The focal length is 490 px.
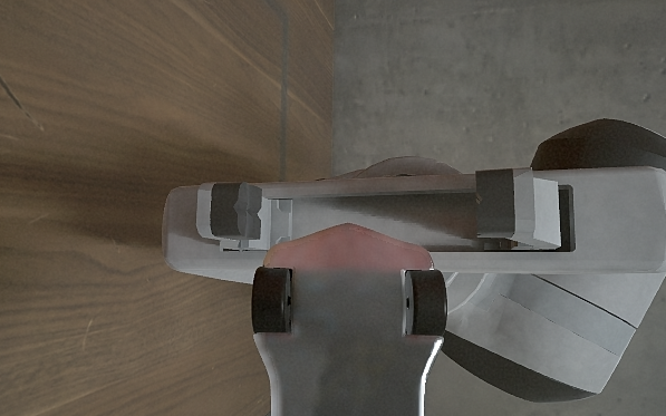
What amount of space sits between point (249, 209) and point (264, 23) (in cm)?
45.2

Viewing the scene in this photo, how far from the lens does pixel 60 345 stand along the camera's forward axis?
0.909 feet

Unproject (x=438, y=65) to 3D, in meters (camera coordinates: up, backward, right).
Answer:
(0.233, -0.805, 0.173)

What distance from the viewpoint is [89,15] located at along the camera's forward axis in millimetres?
299

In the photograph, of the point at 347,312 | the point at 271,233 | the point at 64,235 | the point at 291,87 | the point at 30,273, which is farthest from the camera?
the point at 291,87

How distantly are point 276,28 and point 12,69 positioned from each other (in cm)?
38.4

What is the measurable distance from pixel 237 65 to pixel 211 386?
0.31 m

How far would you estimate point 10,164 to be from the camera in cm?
24.7

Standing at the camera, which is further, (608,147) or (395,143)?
(395,143)

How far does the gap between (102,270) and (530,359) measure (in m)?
0.27

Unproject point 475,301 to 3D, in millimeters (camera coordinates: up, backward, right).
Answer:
(-57, -297, 86)

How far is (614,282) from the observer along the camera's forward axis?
0.901 feet

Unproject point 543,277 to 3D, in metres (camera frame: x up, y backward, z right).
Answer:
(-0.040, -0.284, 0.121)

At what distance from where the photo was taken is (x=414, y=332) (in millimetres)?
76

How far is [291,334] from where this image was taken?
75 millimetres

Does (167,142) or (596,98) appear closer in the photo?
(167,142)

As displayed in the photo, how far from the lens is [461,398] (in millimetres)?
757

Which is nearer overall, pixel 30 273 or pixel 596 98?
pixel 30 273

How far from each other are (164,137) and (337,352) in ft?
1.10

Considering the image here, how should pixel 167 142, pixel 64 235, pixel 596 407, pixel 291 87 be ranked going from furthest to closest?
pixel 596 407
pixel 291 87
pixel 167 142
pixel 64 235

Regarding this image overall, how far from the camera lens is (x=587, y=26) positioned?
2.480ft

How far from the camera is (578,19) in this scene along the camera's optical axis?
76.0cm

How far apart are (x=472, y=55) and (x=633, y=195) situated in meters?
0.69
